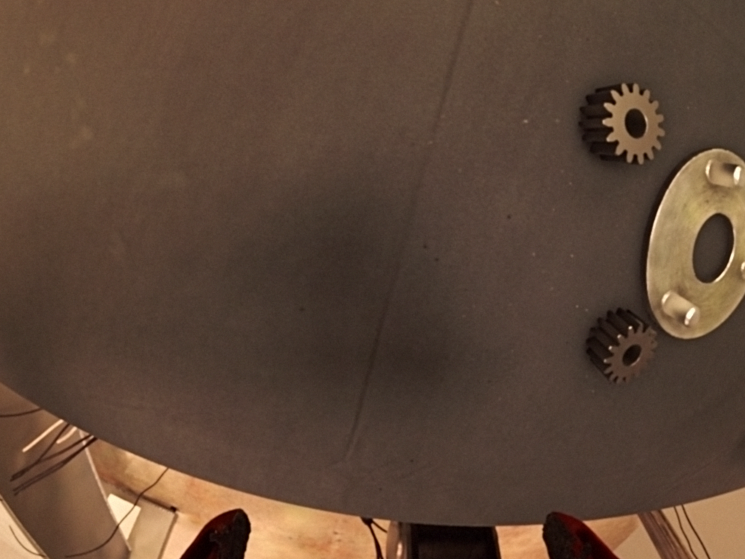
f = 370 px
Query: Measure the gap from the fingertips to the silver carrier plate @ (x=677, y=313). Roughly is fine.
Result: 21 centimetres
Query: Estimate how much forward motion is left before the fingertips draw level with the grey planetary gear @ (x=619, y=138). Roughly is fine.
Result: 9 centimetres
Query: The gripper must shift which way to line up with the grey planetary gear @ (x=619, y=138), left or right?
Result: right
